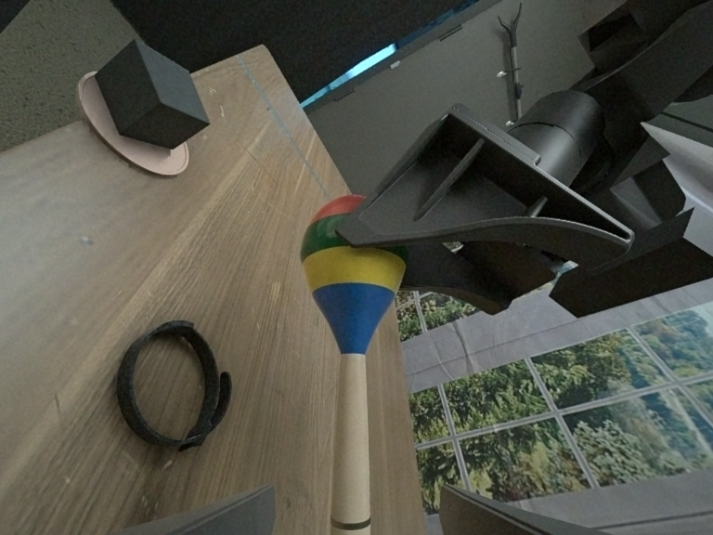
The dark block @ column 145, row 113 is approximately 0.08 metres in width.
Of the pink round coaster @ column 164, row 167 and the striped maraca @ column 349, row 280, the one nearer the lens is the striped maraca.
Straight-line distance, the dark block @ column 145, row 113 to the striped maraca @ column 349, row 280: 0.23 metres.
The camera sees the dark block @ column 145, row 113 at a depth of 0.24 metres.
